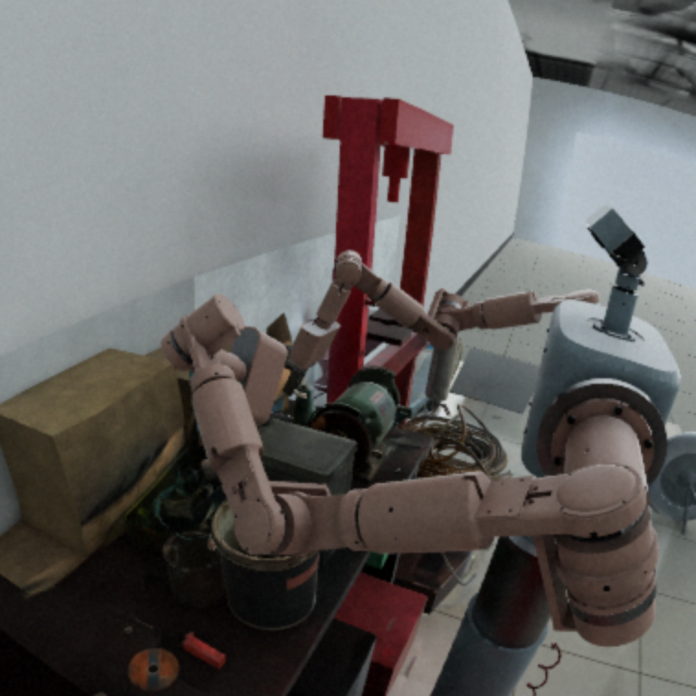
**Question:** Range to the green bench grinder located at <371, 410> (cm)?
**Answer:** 128.3

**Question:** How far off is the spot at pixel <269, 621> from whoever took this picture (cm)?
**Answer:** 83.4

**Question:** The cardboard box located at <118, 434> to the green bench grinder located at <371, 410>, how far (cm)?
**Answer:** 59.9

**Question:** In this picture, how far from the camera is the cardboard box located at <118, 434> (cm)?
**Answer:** 98.5

